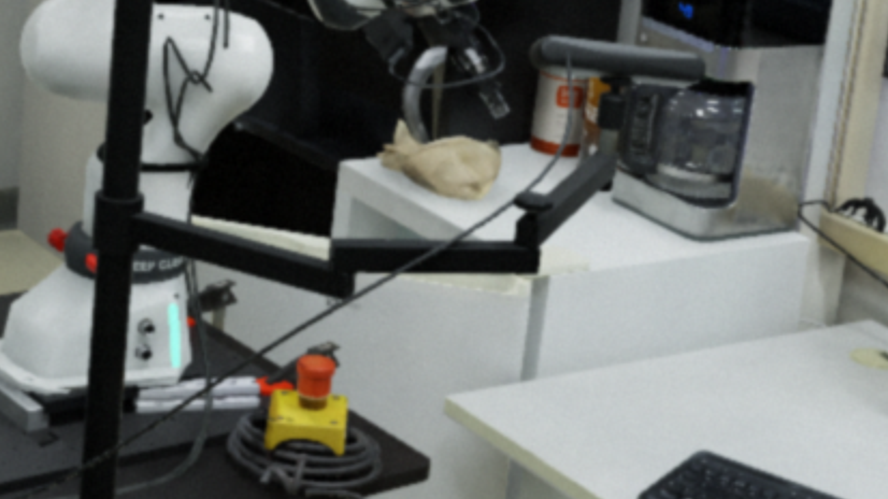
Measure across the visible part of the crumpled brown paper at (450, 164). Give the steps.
True span ≈ 16.5 cm
Endpoints: (385, 150), (498, 175)
Apparent span = √((498 - 385)² + (175 - 150)²) = 116 px
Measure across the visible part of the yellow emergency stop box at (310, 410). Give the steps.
True span ≈ 7.8 cm
Endpoints: (269, 408), (345, 413)
Apparent span = √((345 - 269)² + (413 - 408)²) = 76 px
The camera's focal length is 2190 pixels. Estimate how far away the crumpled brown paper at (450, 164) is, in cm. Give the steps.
Depth = focal length × true span / apparent span = 2190 × 16.5 / 116 = 311.5 cm
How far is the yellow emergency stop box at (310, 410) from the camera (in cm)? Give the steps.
Depth = focal length × true span / apparent span = 2190 × 7.8 / 76 = 224.8 cm
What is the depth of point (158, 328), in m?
2.299
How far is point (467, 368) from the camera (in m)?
2.755
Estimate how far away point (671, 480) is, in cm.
247.3
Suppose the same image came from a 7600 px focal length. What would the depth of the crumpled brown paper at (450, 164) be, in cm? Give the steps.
Depth = focal length × true span / apparent span = 7600 × 16.5 / 116 = 1081.0 cm
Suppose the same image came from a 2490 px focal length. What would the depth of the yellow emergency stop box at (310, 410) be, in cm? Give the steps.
Depth = focal length × true span / apparent span = 2490 × 7.8 / 76 = 255.6 cm
